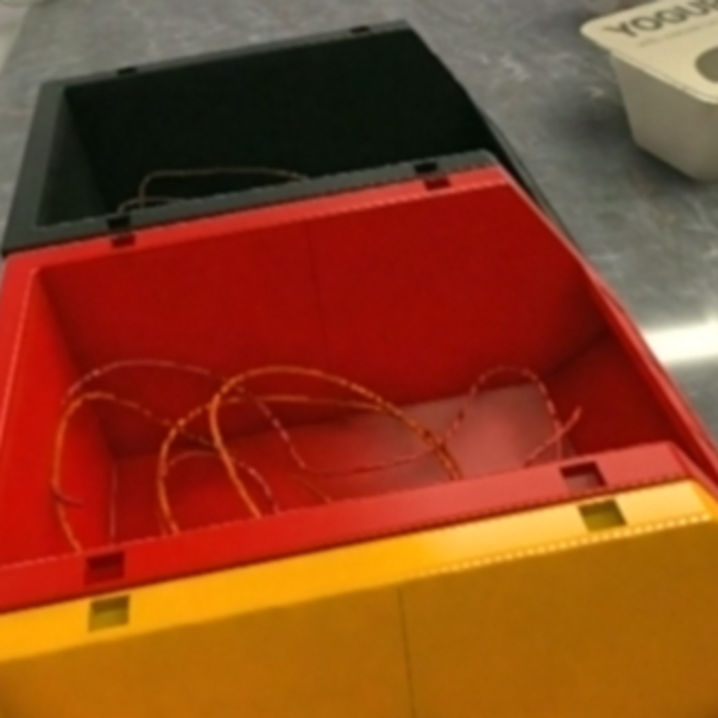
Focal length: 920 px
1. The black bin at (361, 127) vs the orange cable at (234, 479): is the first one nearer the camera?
no
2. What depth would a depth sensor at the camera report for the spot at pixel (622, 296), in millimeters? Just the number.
336
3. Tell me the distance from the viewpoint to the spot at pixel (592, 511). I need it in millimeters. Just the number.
168
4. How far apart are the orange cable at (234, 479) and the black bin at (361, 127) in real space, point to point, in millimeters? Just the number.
184
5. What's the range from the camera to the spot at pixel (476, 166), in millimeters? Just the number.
261
